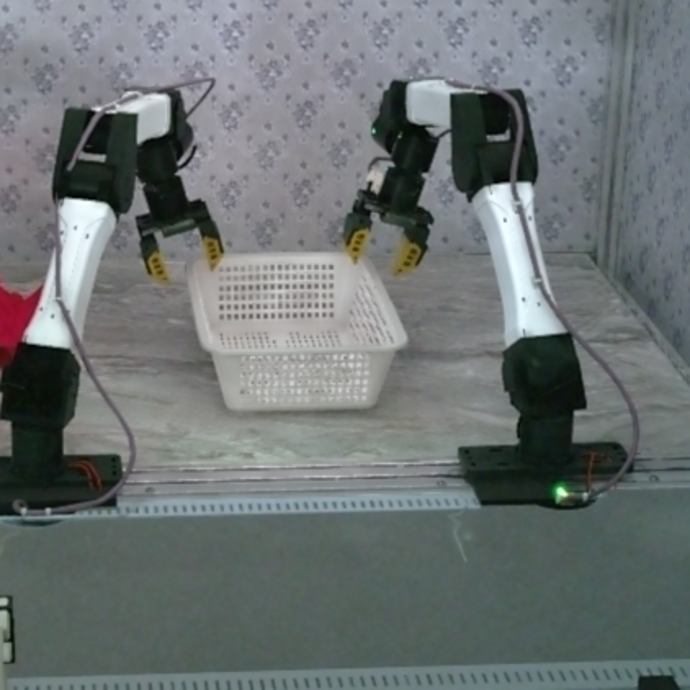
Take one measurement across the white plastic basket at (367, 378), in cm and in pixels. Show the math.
Real span ~ 26.6 cm
Edges: (198, 333), (403, 327)
Span in the image = sqrt((403 - 198)**2 + (333 - 327)**2) = 205 px
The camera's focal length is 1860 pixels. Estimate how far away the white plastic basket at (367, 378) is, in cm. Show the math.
Depth = focal length * real span / span in the image = 1860 * 26.6 / 205 = 241.3 cm
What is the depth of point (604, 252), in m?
2.966
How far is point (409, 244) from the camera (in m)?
2.569
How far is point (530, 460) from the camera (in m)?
2.208
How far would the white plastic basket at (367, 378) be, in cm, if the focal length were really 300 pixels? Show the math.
Depth = focal length * real span / span in the image = 300 * 26.6 / 205 = 38.9 cm
